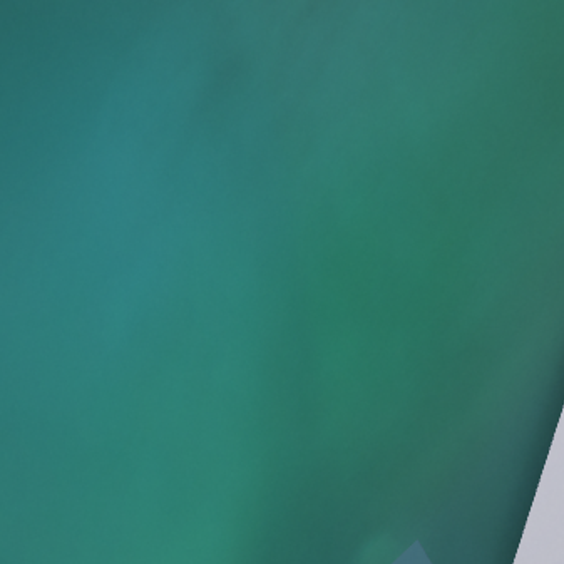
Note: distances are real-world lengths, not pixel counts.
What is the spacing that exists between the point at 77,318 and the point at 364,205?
0.085 m

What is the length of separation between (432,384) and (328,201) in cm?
5.1

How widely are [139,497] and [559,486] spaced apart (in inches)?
3.96

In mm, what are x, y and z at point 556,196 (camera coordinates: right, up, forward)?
(55, 17, 149)

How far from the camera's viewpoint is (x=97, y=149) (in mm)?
226

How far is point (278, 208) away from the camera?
0.612 ft

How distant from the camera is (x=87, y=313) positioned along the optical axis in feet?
0.696

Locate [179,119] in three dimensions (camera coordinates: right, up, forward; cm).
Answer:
(-2.5, 4.2, 21.2)

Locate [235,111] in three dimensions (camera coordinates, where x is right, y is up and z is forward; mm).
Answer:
(-11, 43, 202)

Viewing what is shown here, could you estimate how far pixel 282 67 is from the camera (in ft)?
0.648

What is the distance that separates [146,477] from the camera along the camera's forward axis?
18.7cm

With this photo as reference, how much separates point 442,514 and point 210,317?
0.075 m

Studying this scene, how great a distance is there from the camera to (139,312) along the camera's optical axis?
202mm

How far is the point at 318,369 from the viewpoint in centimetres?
16.9

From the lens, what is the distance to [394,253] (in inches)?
6.53

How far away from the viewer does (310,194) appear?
0.598 feet
